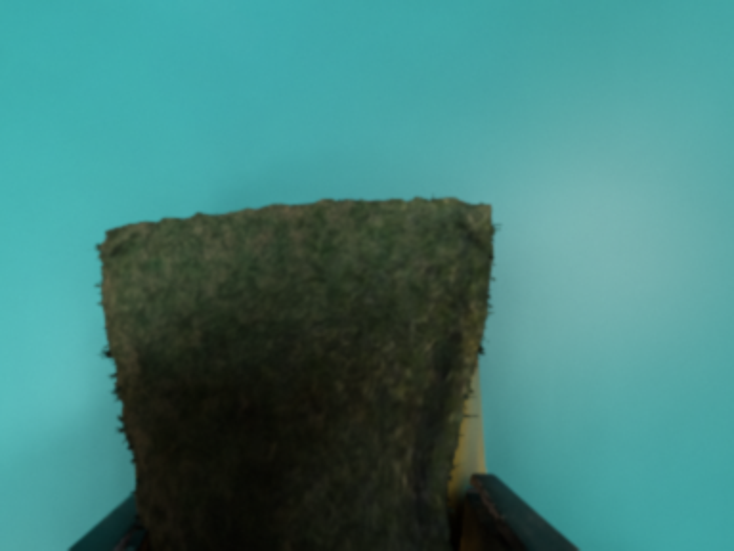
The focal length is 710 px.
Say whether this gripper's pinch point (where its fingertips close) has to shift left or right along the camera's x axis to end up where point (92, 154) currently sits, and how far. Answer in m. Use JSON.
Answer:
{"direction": "left", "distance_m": 0.045}

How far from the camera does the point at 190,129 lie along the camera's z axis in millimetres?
133

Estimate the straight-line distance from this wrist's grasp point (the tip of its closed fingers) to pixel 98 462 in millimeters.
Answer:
46

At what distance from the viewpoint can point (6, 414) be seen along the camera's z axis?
0.403 ft

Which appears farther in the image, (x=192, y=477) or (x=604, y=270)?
(x=604, y=270)

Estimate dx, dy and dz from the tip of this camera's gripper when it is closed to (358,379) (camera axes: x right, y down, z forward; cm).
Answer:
(0.6, -2.1, -1.2)

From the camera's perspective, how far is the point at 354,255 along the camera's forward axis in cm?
8.8

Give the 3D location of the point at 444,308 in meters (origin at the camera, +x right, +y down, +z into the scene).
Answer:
(0.010, 0.004, 0.090)

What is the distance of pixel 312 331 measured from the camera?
8.6 centimetres

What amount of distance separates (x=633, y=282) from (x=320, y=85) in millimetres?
69

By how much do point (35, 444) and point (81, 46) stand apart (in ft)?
0.246

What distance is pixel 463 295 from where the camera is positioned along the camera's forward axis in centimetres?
9.0

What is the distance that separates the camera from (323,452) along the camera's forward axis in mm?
86

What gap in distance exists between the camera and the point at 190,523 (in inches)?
3.19

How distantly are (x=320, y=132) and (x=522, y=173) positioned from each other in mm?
39

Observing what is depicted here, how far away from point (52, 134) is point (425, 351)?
87 mm

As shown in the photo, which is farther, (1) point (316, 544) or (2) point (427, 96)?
(2) point (427, 96)

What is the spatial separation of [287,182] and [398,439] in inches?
2.39

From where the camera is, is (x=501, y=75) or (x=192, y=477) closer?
(x=192, y=477)

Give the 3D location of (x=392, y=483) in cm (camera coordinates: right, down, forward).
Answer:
(0.3, 2.6, 8.8)

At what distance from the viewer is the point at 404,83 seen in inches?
5.39

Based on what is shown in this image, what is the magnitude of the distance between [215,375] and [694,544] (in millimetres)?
92

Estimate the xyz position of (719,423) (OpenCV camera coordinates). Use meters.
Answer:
(0.063, 0.026, 0.129)

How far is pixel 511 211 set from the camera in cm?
13.4
